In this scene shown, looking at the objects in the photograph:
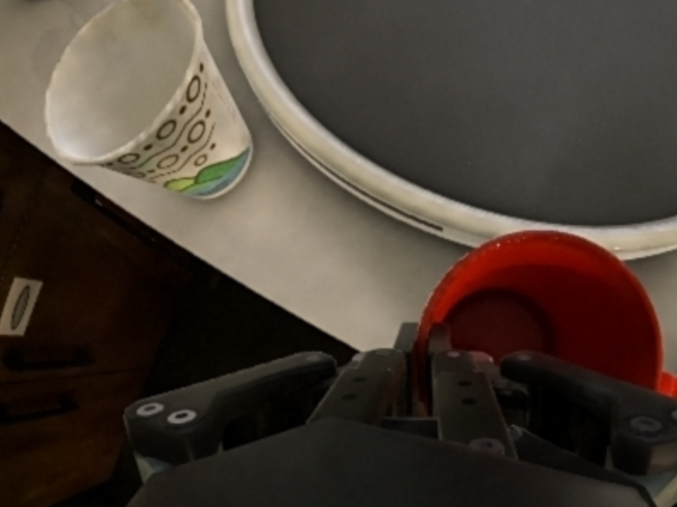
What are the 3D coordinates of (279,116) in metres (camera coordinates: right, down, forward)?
(-0.035, -0.075, 0.249)

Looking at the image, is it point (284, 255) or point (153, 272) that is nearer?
point (284, 255)

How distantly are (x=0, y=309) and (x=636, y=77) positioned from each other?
796mm

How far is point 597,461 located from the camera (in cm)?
8.7

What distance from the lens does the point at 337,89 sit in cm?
25.8

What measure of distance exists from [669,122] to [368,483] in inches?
11.48

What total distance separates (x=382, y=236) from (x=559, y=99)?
0.132 m

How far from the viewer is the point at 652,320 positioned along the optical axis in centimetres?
13.2

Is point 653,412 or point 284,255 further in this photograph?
point 284,255

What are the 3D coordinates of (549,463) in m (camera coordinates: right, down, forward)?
(0.035, 0.037, 0.068)

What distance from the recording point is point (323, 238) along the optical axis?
0.270m

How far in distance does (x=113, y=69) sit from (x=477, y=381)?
0.241 meters

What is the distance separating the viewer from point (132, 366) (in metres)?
0.999

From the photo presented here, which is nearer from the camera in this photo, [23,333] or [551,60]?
[551,60]

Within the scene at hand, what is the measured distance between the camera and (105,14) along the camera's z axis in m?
0.192

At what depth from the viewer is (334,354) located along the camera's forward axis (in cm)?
111.6

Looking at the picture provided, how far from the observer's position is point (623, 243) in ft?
0.666
